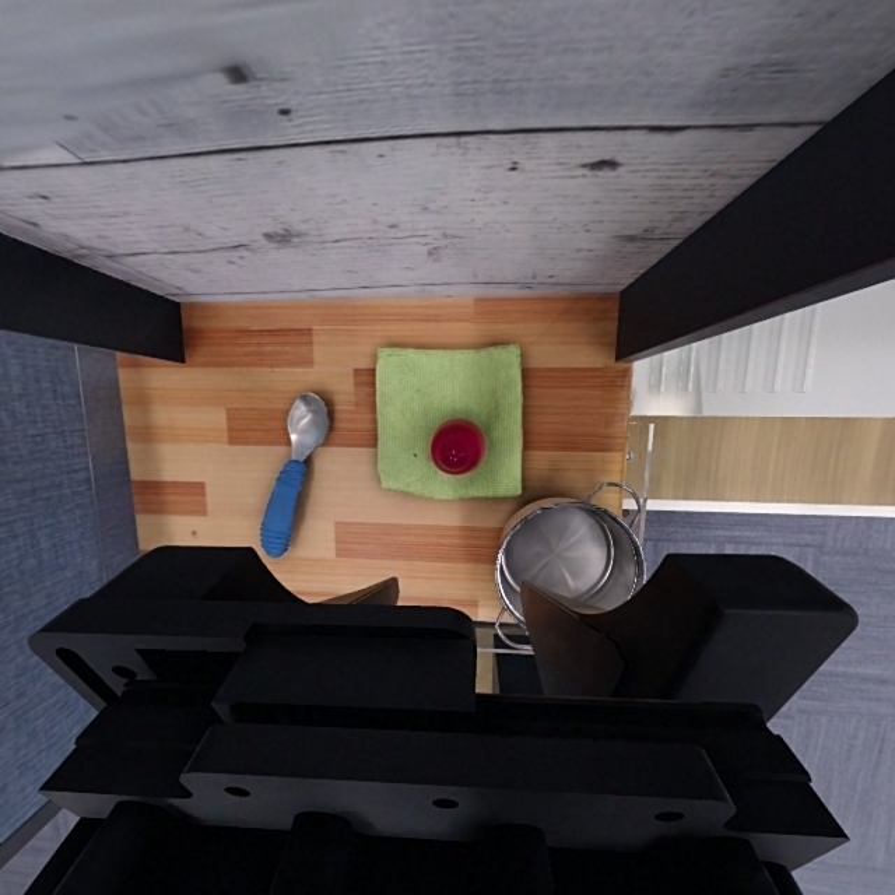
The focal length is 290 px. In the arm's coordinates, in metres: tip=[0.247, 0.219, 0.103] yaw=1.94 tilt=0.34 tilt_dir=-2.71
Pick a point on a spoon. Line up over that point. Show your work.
Spoon: at (312, 424)
Spot straight below the gripper: (462, 528)
Error right in the picture ≈ -0.116 m
Error up in the picture ≈ 0.082 m
Picture right, in the arm's axes = (cos(yaw), sin(yaw)) = (cos(1.94), sin(1.94)) = (-0.361, 0.933)
Picture up, in the arm's axes = (-sin(yaw), cos(yaw)) = (-0.933, -0.361)
Move = error right × picture right + error up × picture up = -0.116 × (-0.361, 0.933) + 0.082 × (-0.933, -0.361) = (-0.035, -0.138) m
New position = tip + move = (0.247, 0.219) + (-0.035, -0.138) = (0.212, 0.081) m
Distance to move = √((-0.035)² + (-0.138)²) = 0.142 m
Lined up already (within 0.02 m)? 0.142 ≥ 0.02, so no
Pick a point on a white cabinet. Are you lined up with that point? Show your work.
White cabinet: at (697, 506)
Spot straight below the gripper: (462, 528)
Error right in the picture ≈ 0.262 m
Error up in the picture ≈ -0.017 m (as if seen from straight overhead; perspective puts the point's pixel above the landing spot)
Picture right, in the arm's axes = (cos(yaw), sin(yaw)) = (cos(1.94), sin(1.94)) = (-0.361, 0.933)
Picture up, in the arm's axes = (-sin(yaw), cos(yaw)) = (-0.933, -0.361)
Move = error right × picture right + error up × picture up = 0.262 × (-0.361, 0.933) + (-0.017) × (-0.933, -0.361) = (-0.079, 0.251) m
New position = tip + move = (0.247, 0.219) + (-0.079, 0.251) = (0.168, 0.470) m
Distance to move = √((-0.079)² + 0.251²) = 0.263 m
Lined up (within 0.02 m)? 0.263 ≥ 0.02, so no
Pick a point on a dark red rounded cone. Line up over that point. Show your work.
Dark red rounded cone: at (456, 437)
Spot straight below the gripper: (462, 528)
Error right in the picture ≈ -0.003 m
Error up in the picture ≈ 0.075 m
Picture right, in the arm's axes = (cos(yaw), sin(yaw)) = (cos(1.94), sin(1.94)) = (-0.361, 0.933)
Picture up, in the arm's axes = (-sin(yaw), cos(yaw)) = (-0.933, -0.361)
Move = error right × picture right + error up × picture up = -0.003 × (-0.361, 0.933) + 0.075 × (-0.933, -0.361) = (-0.069, -0.030) m
New position = tip + move = (0.247, 0.219) + (-0.069, -0.030) = (0.178, 0.189) m
Distance to move = √((-0.069)² + (-0.030)²) = 0.075 m
Lined up already (within 0.02 m)? 0.075 ≥ 0.02, so no
